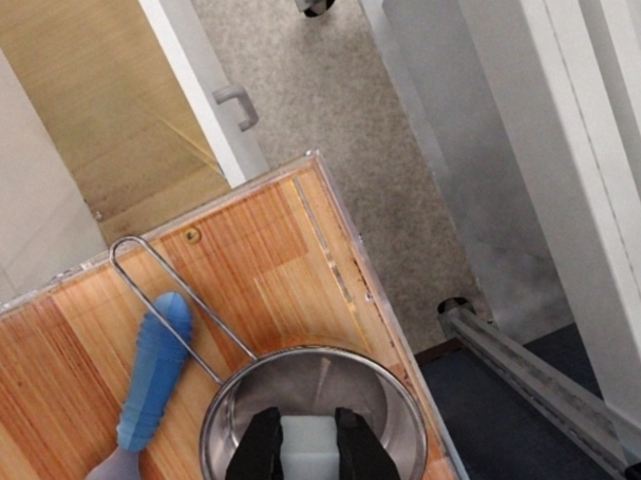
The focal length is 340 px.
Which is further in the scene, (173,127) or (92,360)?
(173,127)

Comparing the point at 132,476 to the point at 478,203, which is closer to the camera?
the point at 132,476

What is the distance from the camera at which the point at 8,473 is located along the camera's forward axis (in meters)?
0.166

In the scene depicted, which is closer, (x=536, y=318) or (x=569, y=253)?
(x=569, y=253)

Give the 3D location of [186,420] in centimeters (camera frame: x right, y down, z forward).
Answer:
(-7.0, 9.4, 16.9)

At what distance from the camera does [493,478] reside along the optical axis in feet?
1.416

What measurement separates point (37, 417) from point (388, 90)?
0.684 meters

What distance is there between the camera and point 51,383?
0.529 feet

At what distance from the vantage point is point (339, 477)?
0.128 m

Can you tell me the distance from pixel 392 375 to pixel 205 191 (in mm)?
168

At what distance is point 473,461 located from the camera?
1.521ft

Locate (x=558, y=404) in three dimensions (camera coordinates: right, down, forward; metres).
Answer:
(0.250, 0.176, 0.375)

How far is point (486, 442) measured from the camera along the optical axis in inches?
19.05

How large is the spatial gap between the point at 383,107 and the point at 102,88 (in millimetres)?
543

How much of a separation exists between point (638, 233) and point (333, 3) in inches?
24.64

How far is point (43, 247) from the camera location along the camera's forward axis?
0.567 ft

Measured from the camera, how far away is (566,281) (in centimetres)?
20.7
